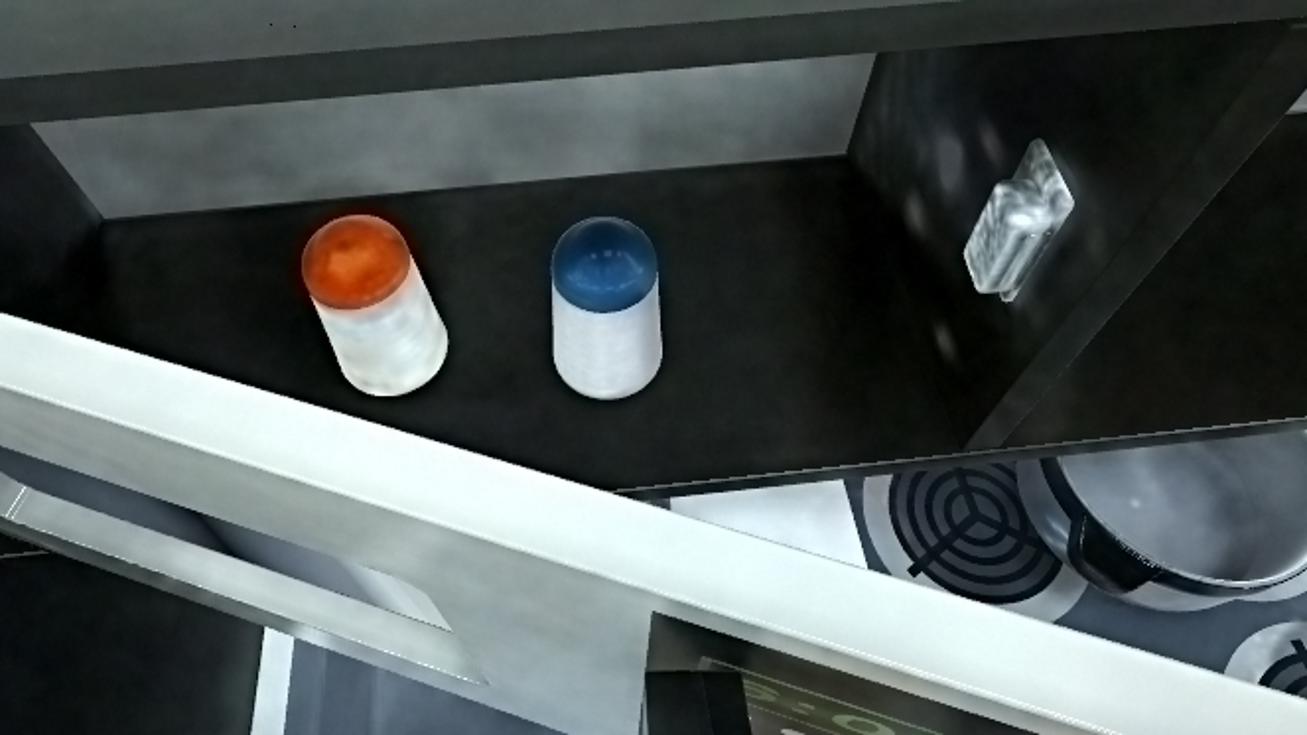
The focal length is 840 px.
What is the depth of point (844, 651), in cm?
8.0
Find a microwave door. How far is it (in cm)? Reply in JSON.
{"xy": [395, 566], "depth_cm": 11.1}
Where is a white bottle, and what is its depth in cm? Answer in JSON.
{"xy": [343, 270], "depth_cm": 21.9}
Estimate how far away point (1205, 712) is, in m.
0.076
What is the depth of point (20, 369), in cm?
9.9
